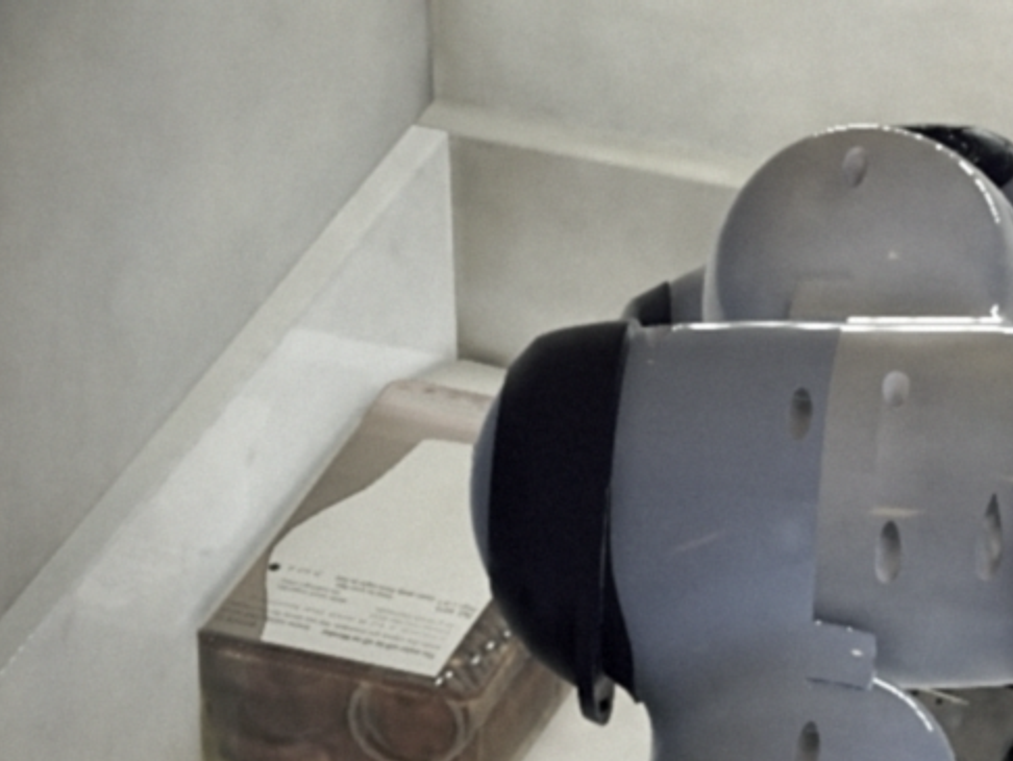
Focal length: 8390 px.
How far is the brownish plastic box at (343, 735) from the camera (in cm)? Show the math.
Real size ≈ 13.9 cm
Edges: (200, 734), (537, 738)
Size in the image = √((537 - 200)² + (738 - 734)²) = 337 px
Depth = focal length × real size / size in the image = 8390 × 13.9 / 337 = 346.1 cm
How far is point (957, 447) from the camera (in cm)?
249.8
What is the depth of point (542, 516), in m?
2.508
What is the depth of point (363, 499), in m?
3.503
